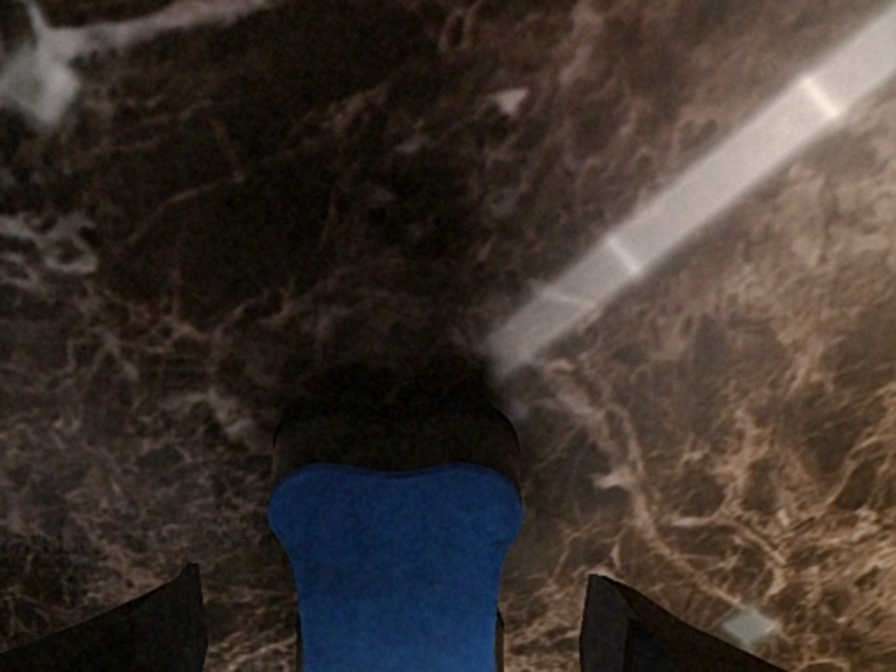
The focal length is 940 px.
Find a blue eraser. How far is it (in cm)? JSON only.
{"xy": [364, 531], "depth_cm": 14.7}
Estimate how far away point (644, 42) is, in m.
0.119
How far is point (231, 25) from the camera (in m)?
0.117
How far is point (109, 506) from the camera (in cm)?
16.8
